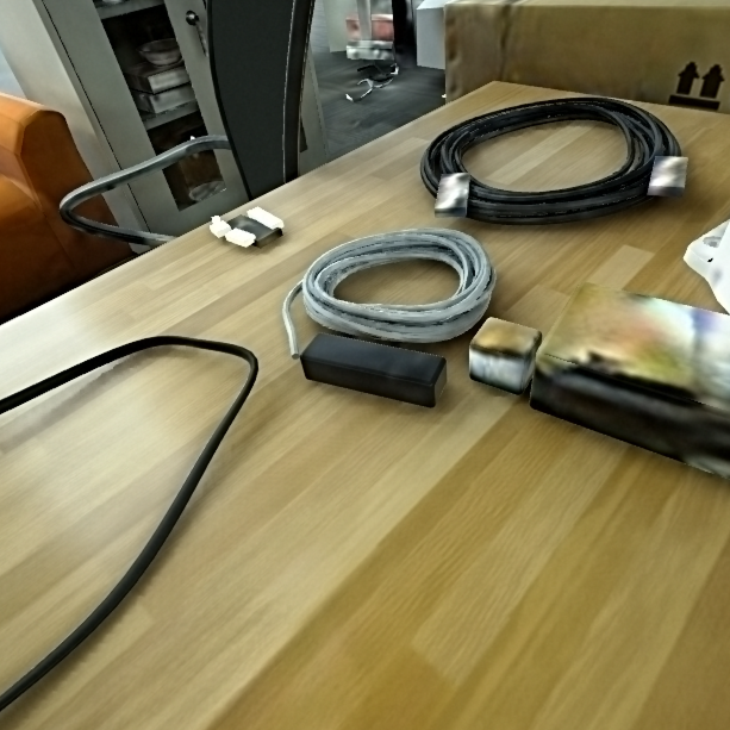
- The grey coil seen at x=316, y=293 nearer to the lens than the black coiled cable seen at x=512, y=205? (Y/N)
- Y
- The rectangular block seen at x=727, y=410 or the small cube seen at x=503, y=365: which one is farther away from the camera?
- the small cube
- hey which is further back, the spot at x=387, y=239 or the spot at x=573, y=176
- the spot at x=573, y=176
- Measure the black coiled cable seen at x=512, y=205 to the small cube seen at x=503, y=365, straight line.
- 196 mm
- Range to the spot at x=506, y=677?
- 192 mm
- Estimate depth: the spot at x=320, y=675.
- 203 mm
